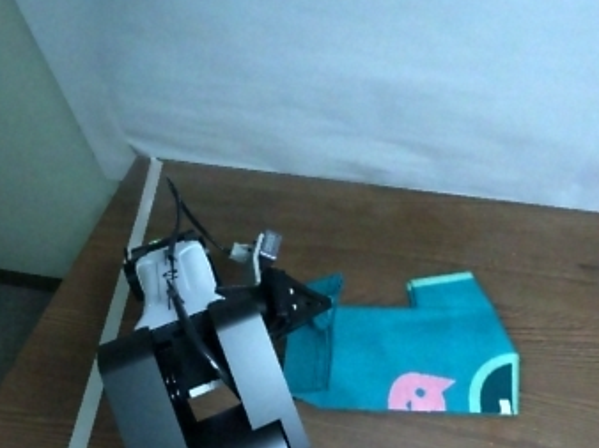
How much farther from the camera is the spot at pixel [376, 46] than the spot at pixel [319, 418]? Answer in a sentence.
The offset in depth of the spot at pixel [376, 46] relative to the spot at pixel [319, 418] is 4.0 in.
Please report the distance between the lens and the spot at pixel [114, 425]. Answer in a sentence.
The distance from the camera to the spot at pixel [114, 425] is 23.5 in.
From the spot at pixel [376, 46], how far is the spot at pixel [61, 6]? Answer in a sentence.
The direct distance between the spot at pixel [376, 46] and the spot at pixel [61, 6] works out to 19.9 in.
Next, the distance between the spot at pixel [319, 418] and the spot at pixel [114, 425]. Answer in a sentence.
The spot at pixel [319, 418] and the spot at pixel [114, 425] sit about 11.3 in from each other.
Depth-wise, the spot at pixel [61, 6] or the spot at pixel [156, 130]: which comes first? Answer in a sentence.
From the camera's viewpoint, the closer of the spot at pixel [61, 6] and the spot at pixel [156, 130] is the spot at pixel [61, 6].
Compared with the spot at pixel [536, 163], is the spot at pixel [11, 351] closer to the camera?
Nope
